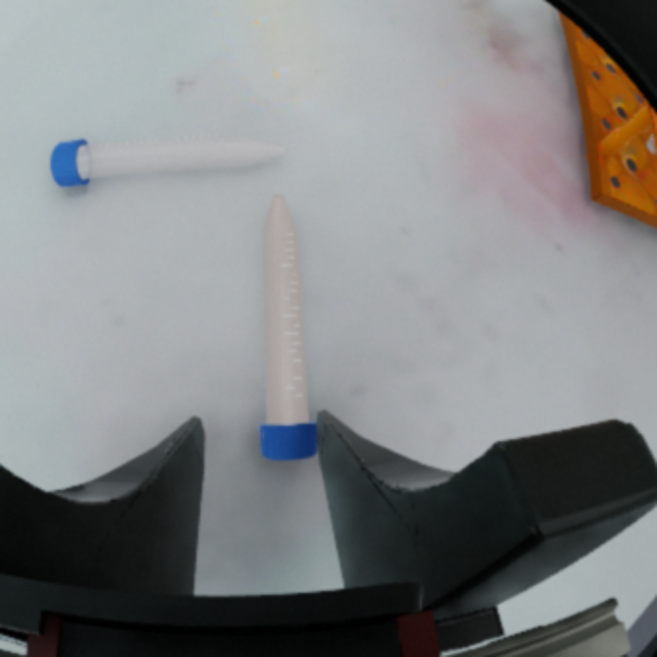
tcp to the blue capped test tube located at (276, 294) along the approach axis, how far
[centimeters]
Roughly 4 centimeters ahead of the tips.
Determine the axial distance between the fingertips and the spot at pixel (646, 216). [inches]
It's 3 inches.
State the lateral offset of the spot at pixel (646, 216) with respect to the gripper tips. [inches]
8 inches right, more or less.
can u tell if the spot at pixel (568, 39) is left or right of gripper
Right, no doubt.
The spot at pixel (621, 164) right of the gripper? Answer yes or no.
yes
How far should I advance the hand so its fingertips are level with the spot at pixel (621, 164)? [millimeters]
It's 88 millimeters.
